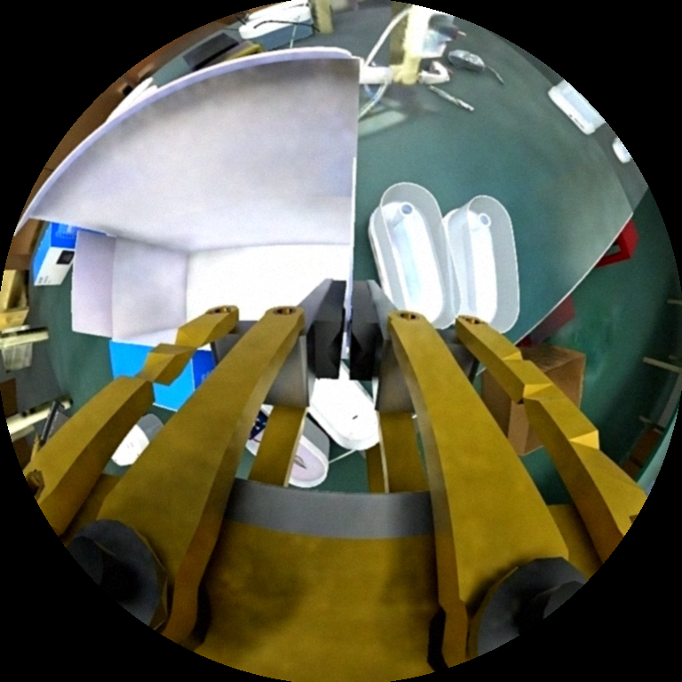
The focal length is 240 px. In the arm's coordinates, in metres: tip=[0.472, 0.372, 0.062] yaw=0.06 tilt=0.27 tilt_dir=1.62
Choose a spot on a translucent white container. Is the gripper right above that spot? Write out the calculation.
Translucent white container: pixel (408, 206)
Going straight down, the gripper lands at: (349, 300)
Offset right in the image ≈ 0.063 m
Offset up in the image ≈ 0.116 m
Image right, in the arm's axes = (cos(yaw), sin(yaw)) = (cos(0.06), sin(0.06)) = (0.998, 0.060)
Image up, in the arm's axes = (-sin(yaw), cos(yaw)) = (-0.060, 0.998)
Move = offset right · image right + offset up · image up = 0.063 · (0.998, 0.060) + 0.116 · (-0.060, 0.998) = (0.056, 0.120) m
Goal = tip + move = (0.472, 0.372) + (0.056, 0.120) = (0.528, 0.492) m
Length of the move = √(0.056² + 0.120²) = 0.132 m
Lined up (within 0.02 m)? 0.132 ≥ 0.02, so no
